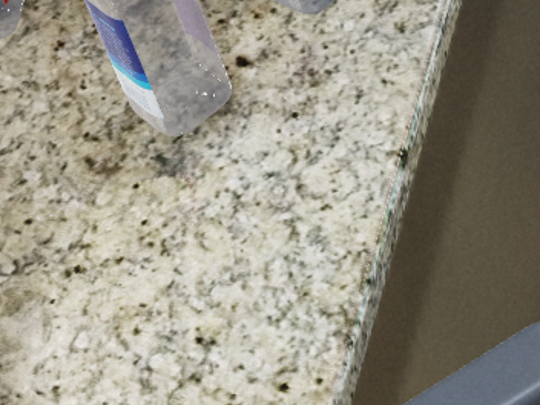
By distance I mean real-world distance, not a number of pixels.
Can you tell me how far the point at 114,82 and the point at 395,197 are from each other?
0.237 meters

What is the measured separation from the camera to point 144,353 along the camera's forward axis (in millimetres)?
1610

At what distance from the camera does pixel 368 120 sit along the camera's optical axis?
5.539 feet

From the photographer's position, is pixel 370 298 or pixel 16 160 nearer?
pixel 370 298

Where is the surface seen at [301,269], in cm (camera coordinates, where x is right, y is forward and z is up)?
(2.0, 162.2, -4.2)

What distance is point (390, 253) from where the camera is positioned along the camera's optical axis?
1641 millimetres

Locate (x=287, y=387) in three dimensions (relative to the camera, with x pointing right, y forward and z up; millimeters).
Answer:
(11, 1565, -112)

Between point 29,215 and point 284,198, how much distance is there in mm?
175

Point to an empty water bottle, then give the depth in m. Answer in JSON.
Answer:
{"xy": [140, 8], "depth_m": 1.629}

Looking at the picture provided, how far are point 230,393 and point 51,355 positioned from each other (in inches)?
5.06

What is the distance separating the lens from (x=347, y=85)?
1713mm

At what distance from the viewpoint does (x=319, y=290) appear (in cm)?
160.7

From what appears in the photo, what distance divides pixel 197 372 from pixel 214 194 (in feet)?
0.470

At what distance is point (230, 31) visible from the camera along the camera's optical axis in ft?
5.818

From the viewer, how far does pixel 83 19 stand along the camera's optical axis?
181.8 cm

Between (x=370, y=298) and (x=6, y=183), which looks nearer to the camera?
(x=370, y=298)

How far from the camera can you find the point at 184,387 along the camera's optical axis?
62.38 inches
